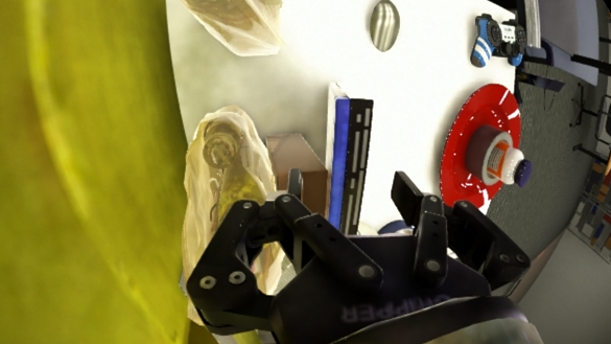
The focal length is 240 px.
**Question:** wrist view, how much up or down to line the jaws with the silver spoon near (384, 31) in centimeters?
**Answer:** 12.4 up

**Question:** wrist view, how much up or down to line the jaws with pixel (455, 84) in centimeters?
**Answer:** 7.1 up

**Question:** wrist view, how much up or down to line the jaws with pixel (149, 95) in centimeters?
**Answer:** 5.9 up

**Question:** How far ahead of the fingertips is the silver spoon near (384, 31), measured along the gripper's pointing direction in centimeters?
**Answer:** 14.3

**Question:** Figure out whether the duct tape roll near (480, 142) lies left or right of the hand.
**Answer:** right

**Question:** how much do we shift the wrist sideways to center the fingers on the silver spoon near (384, 31)
Report lengths in centimeters.
**Answer:** 6.8 right

**Question:** Sideways distance, fingertips to the white bottle near (504, 160) in centimeters?
**Answer:** 29.9 right

